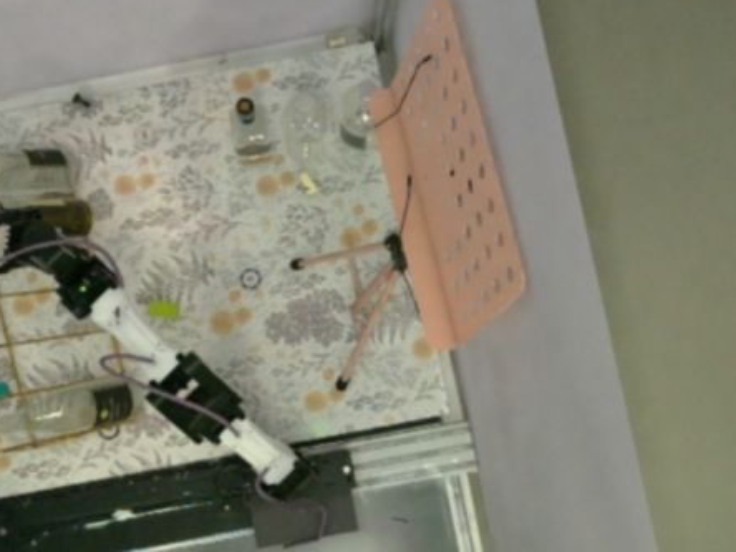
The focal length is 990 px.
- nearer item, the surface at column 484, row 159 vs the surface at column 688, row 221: surface at column 484, row 159
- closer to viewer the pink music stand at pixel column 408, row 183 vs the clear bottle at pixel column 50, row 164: pink music stand
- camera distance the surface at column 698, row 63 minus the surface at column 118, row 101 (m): 0.86
